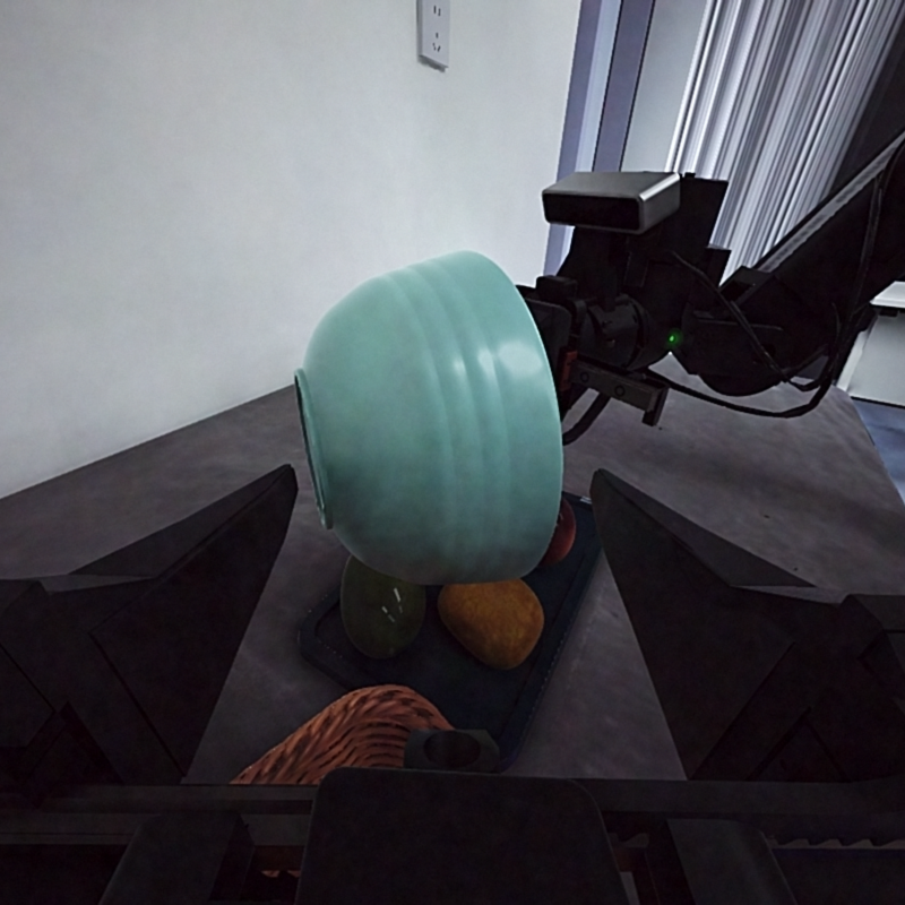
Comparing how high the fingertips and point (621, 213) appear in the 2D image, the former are lower.
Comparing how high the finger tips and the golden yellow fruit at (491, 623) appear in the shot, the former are higher.
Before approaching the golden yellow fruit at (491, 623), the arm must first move 1.1 inches to the right and 5.8 inches down.
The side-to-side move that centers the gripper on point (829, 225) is 8.5 inches to the right.
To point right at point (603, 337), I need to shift 3.5 inches to the right and 0.4 inches up.
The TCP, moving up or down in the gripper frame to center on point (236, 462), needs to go 7.1 inches down.
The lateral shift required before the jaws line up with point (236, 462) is 9.3 inches to the left.
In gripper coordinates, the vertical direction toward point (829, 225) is up.
